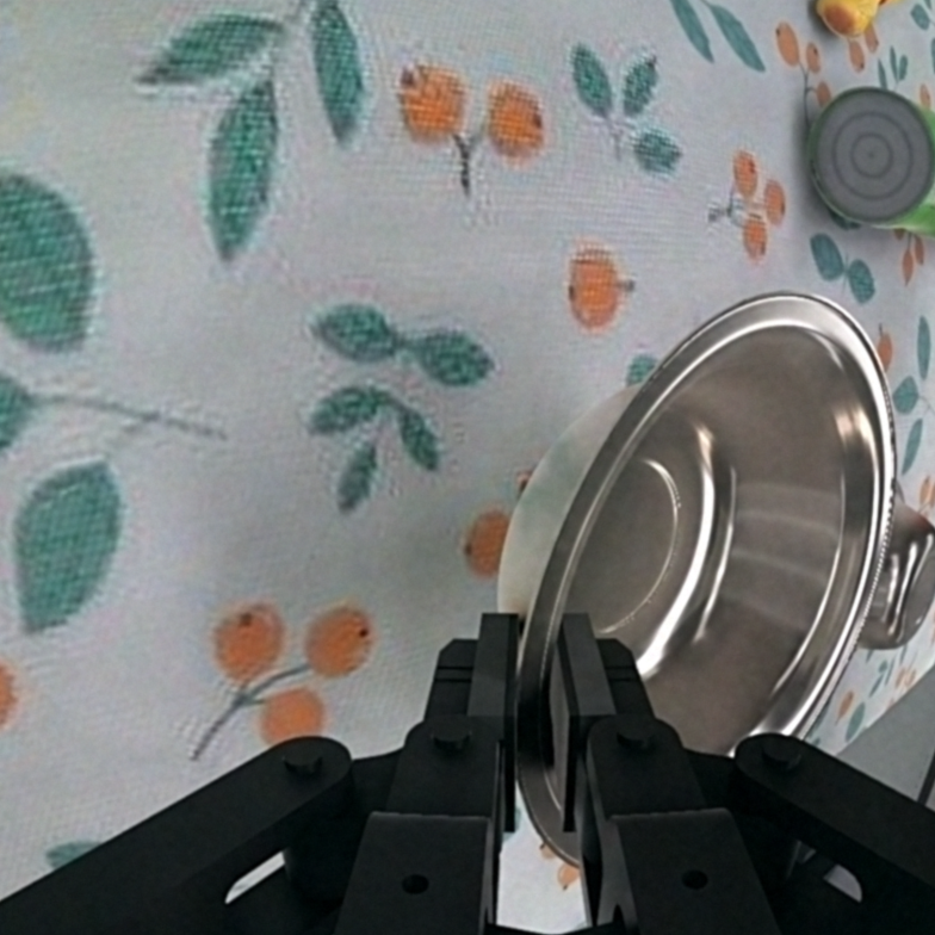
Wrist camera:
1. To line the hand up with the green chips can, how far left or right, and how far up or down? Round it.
right 17 cm, up 14 cm
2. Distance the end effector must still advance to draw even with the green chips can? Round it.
16 cm
